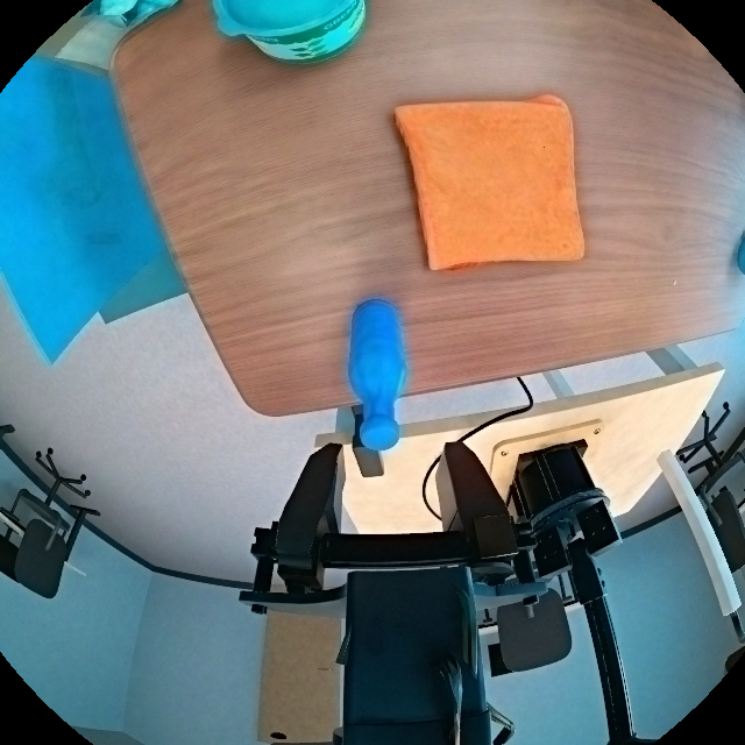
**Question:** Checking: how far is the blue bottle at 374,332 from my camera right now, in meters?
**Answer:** That's 0.176 m.

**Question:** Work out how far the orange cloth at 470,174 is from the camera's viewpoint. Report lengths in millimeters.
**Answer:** The orange cloth at 470,174 sits about 149 mm away.

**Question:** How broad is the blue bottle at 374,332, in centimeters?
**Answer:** Maybe 3.0 cm.

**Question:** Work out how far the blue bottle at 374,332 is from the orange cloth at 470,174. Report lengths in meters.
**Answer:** Around 0.107 m.

